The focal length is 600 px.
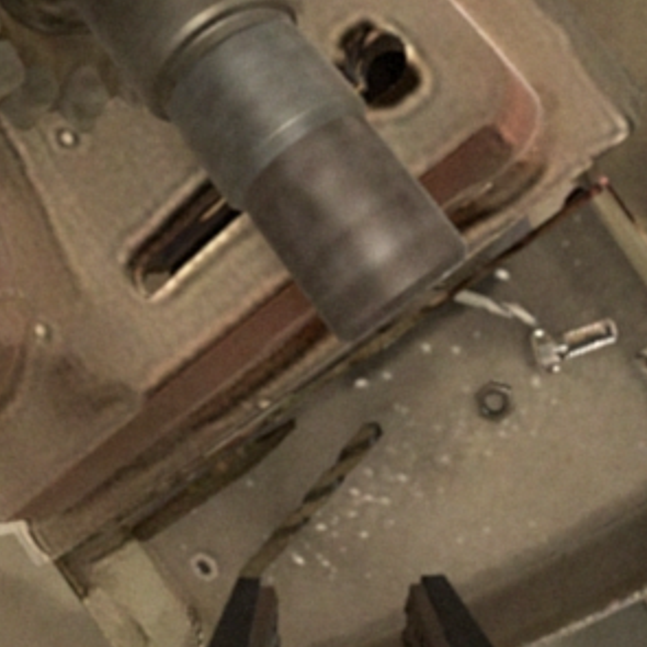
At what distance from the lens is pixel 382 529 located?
0.277m

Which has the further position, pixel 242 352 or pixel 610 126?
pixel 242 352

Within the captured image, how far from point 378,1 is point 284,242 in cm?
9.2

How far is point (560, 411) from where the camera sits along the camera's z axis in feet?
0.793

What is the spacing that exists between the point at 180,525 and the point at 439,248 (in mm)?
276

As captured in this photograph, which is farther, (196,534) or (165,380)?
(196,534)

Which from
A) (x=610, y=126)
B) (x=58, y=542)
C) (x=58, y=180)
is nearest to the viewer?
(x=610, y=126)

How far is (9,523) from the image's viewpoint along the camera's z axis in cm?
23.7

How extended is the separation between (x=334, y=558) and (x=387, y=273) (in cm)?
23.6

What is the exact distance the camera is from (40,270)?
19.9 centimetres

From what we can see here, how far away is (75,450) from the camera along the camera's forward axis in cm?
20.5

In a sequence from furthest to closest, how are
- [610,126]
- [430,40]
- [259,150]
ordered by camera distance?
[610,126]
[430,40]
[259,150]

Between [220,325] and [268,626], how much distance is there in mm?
111

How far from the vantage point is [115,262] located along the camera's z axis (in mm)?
186

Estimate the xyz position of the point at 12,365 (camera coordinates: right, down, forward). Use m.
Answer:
(-0.120, 0.017, 0.211)

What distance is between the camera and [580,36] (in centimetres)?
16.4

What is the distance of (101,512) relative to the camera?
0.256m

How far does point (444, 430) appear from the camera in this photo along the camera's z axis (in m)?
0.260

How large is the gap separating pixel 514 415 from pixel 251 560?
0.497ft

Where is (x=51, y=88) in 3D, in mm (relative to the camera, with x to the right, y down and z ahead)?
(-61, -53, 120)

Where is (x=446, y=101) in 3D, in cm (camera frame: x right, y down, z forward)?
(3.2, -5.6, 14.5)

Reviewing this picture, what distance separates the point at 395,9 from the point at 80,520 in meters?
0.253
